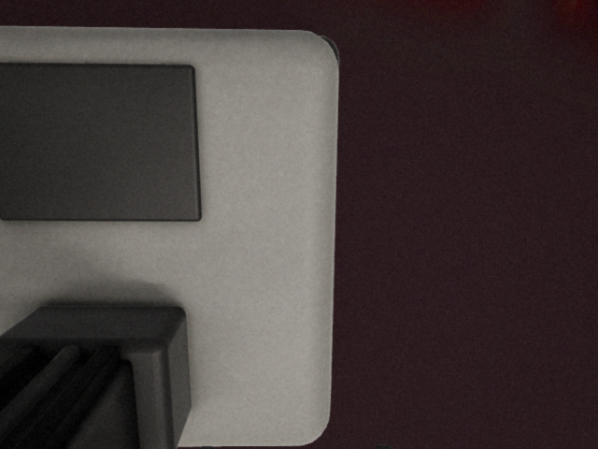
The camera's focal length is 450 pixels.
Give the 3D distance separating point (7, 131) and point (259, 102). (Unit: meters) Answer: 0.238 meters
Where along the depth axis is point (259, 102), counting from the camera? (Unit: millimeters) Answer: 428 millimeters
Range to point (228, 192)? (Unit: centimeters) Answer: 44.8 centimeters
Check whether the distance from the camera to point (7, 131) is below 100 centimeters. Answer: yes
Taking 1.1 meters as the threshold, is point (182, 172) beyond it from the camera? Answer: no
